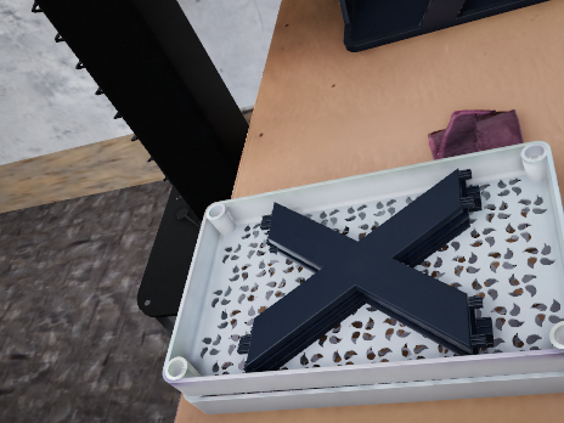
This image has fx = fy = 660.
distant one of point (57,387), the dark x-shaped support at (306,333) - Point (57,387).
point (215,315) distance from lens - 529 mm.
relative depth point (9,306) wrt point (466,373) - 1668 mm.
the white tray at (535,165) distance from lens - 474 mm.
